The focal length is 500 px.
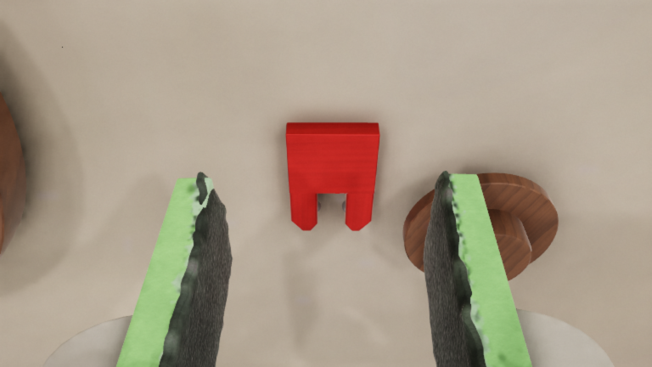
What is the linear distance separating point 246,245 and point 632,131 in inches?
4.22

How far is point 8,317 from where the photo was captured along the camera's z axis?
0.177 metres

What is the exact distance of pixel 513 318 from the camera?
6.6cm

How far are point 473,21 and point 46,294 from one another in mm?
157

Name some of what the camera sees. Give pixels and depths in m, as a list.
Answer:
- red forked block (312,157): 0.120 m

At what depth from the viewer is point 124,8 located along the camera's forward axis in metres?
0.100

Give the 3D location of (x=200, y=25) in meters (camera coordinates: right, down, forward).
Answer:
(-0.026, -0.032, 0.102)

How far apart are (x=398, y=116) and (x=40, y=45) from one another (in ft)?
0.262

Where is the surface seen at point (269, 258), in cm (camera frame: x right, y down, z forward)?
(-1.8, 2.3, 15.5)

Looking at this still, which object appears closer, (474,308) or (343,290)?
(474,308)

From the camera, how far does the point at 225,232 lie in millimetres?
93

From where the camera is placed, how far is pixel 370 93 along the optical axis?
0.374 ft

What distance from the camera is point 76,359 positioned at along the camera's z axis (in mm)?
65

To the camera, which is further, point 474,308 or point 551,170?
point 551,170

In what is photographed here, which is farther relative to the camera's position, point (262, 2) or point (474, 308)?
point (262, 2)

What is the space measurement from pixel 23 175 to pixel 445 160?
0.104 meters

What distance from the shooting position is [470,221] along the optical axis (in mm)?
79

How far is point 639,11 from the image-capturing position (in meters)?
0.101
